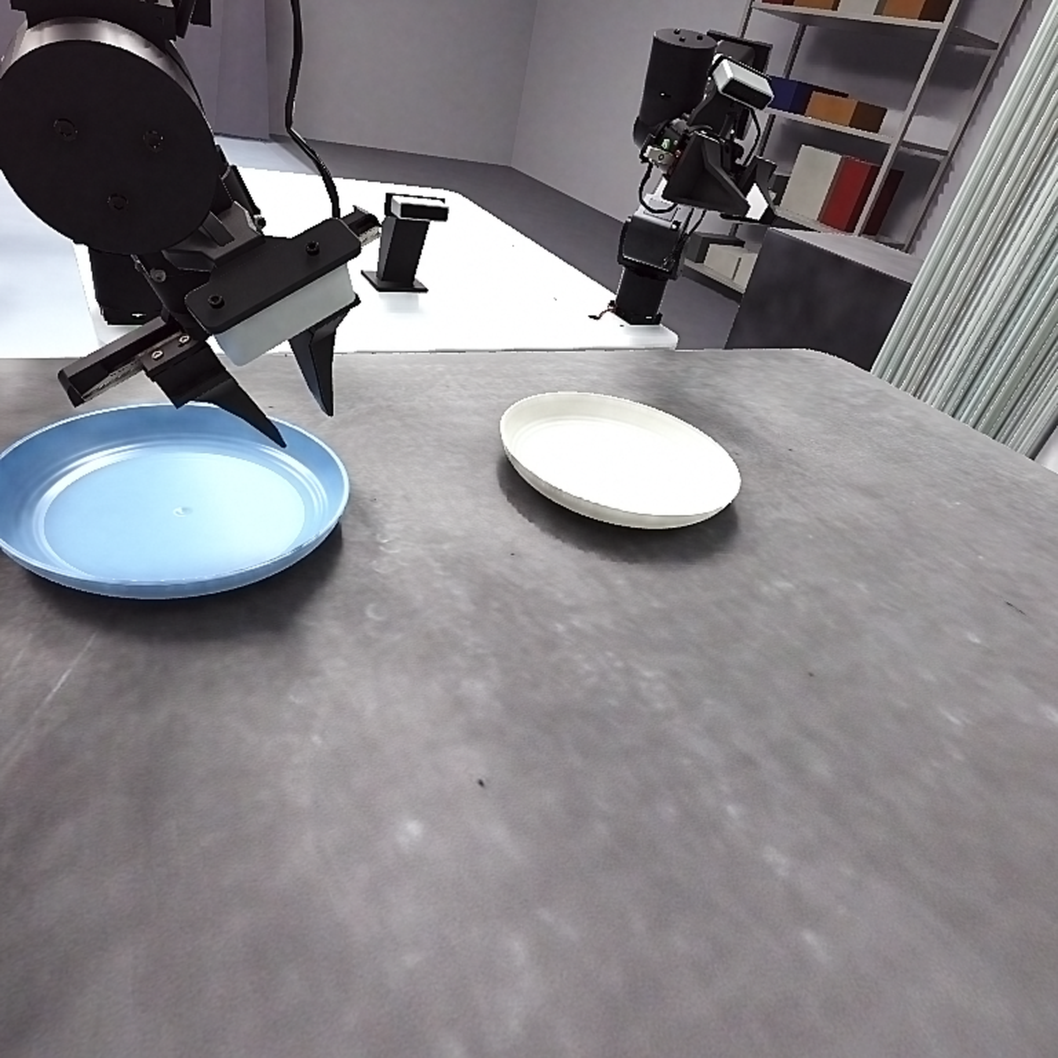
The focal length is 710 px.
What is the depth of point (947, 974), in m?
0.293
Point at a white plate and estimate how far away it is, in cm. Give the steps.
Position in the image: (656, 470)
Endpoints: (500, 432), (738, 491)
Span in the image = sqrt((738 - 500)**2 + (491 - 432)**2) = 245 px
Real span ~ 19.7 cm
Depth = focal length * real span / span in the image = 710 * 19.7 / 245 = 57.1 cm
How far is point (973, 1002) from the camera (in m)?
0.286
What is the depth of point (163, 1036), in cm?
22.6
